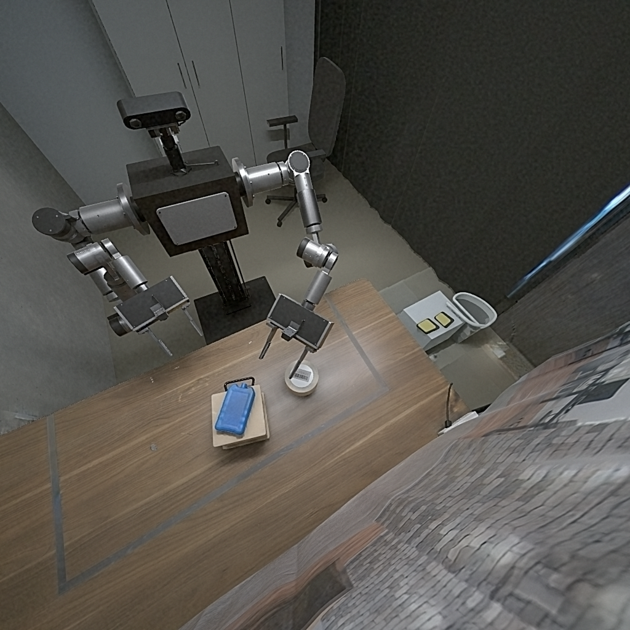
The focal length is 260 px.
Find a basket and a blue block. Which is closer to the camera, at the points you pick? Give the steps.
Basket: pixel (476, 307), depth ≈ 189.5 cm
Blue block: pixel (226, 421), depth ≈ 75.5 cm
Depths: 75.5 < 189.5
Answer: blue block
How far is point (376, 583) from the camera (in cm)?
30.9
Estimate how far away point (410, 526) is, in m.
0.39
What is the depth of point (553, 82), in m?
1.21
